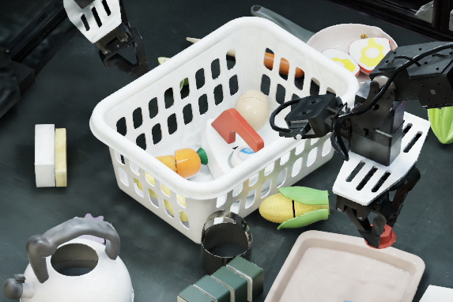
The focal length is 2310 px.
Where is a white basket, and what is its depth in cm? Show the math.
Pixel: (236, 33)
Opposite edges: (122, 190), (332, 60)
Size in pixels = √((332 − 122)² + (190 − 60)²) = 247 px
True size ≈ 28.6 cm
Distance = focal length × true size / size in pixels = 2310 × 28.6 / 247 = 267.5 cm
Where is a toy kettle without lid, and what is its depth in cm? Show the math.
Pixel: (67, 291)
Opposite edges: (13, 299), (126, 268)
Size in pixels = √((126 − 13)² + (299 − 268)²) = 117 px
True size ≈ 12.9 cm
Distance = focal length × true size / size in pixels = 2310 × 12.9 / 117 = 254.7 cm
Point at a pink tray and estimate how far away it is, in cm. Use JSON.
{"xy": [300, 288], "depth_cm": 256.5}
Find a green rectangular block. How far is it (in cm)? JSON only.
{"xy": [210, 286], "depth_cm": 251.8}
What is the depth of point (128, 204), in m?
2.664
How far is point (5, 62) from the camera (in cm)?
279.3
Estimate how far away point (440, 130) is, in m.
2.720
